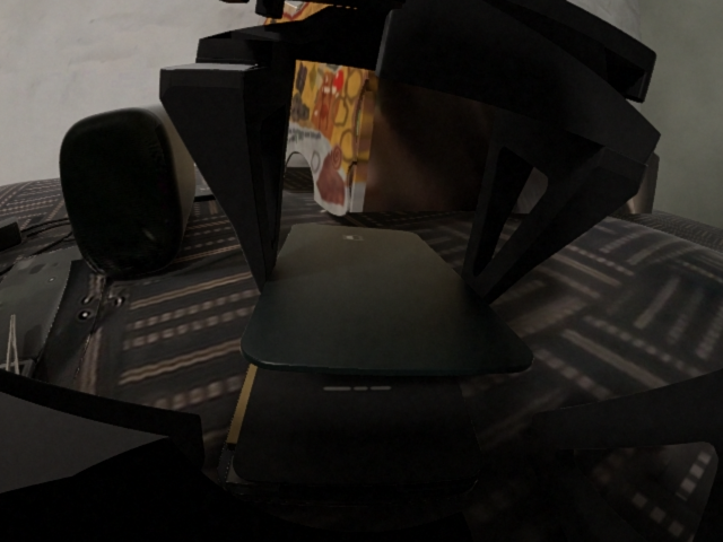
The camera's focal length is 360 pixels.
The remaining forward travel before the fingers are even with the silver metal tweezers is 1.6 centimeters.
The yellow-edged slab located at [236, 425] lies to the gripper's left.
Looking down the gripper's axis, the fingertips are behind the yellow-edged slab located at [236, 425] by 0.5 centimeters.
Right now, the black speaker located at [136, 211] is 15.9 centimeters from the gripper tips.
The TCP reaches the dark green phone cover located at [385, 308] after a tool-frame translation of 0.5 centimeters right, 3.6 centimeters up and 1.4 centimeters forward.
